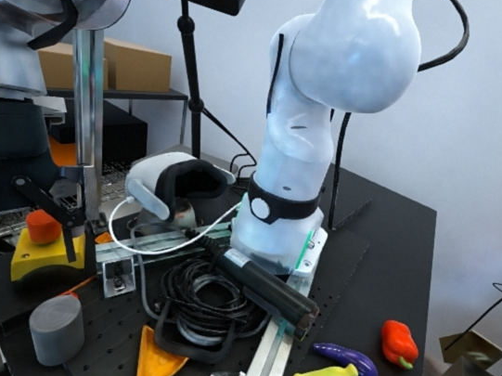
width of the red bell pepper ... 49 mm
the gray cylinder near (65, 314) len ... 73 mm
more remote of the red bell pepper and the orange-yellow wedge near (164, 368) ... The red bell pepper
